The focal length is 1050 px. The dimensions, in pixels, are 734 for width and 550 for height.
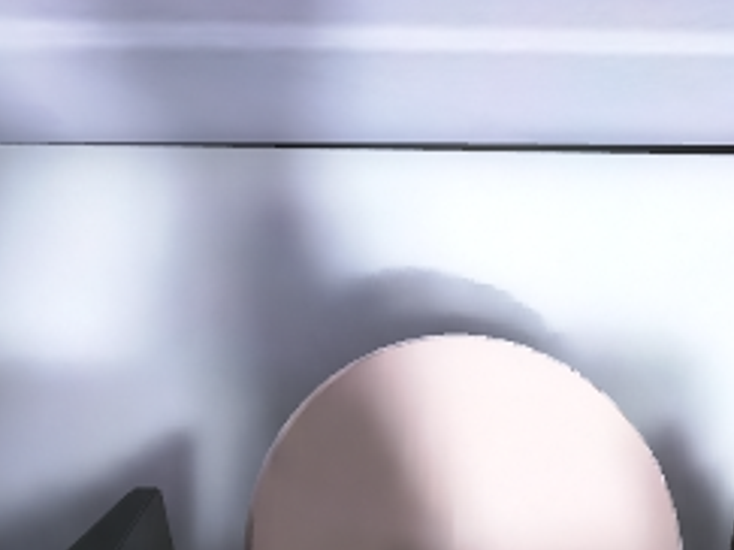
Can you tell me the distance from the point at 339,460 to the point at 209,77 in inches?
2.24

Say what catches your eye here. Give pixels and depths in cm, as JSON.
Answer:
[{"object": "pink round container", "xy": [379, 497], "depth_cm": 12.2}]

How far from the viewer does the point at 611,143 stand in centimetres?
16.8

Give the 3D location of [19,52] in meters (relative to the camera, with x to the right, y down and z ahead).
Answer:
(-0.045, -0.029, 0.140)

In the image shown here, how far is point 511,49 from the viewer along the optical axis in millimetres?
137

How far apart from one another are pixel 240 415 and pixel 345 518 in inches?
1.58

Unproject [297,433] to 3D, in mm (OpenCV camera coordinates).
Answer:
(-8, 18, 125)

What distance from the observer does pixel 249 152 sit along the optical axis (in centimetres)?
16.9

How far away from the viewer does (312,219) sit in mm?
165

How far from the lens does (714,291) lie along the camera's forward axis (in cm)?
16.0

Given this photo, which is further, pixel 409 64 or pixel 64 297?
pixel 64 297

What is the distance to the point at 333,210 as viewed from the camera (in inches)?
6.52

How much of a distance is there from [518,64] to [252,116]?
42mm

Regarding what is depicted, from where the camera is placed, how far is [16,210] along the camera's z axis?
0.167 metres

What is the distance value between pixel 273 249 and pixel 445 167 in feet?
0.099

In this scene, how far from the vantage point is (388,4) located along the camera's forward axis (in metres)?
0.126
